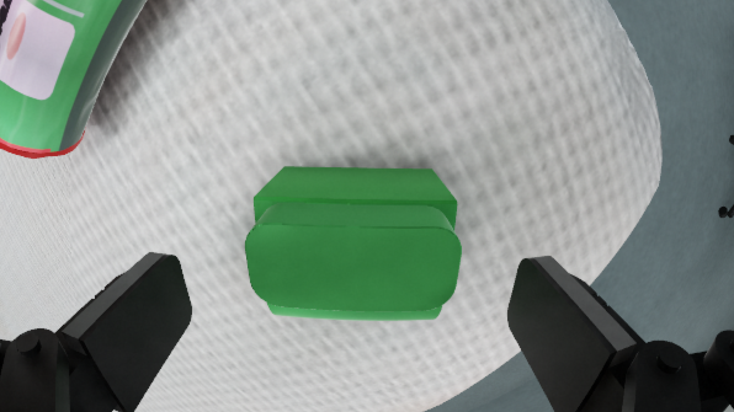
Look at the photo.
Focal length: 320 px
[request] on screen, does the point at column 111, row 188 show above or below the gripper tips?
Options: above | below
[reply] above
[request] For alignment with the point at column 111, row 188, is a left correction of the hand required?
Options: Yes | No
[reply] Yes
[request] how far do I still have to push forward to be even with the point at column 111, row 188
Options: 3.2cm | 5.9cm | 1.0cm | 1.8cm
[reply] 5.9cm
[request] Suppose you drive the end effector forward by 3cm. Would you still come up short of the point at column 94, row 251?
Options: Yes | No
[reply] Yes
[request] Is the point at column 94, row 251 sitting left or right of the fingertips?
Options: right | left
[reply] left
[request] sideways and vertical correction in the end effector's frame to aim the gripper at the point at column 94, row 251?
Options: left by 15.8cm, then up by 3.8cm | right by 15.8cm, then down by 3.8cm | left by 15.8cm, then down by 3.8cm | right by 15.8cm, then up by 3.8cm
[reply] left by 15.8cm, then down by 3.8cm
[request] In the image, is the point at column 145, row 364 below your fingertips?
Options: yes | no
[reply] yes
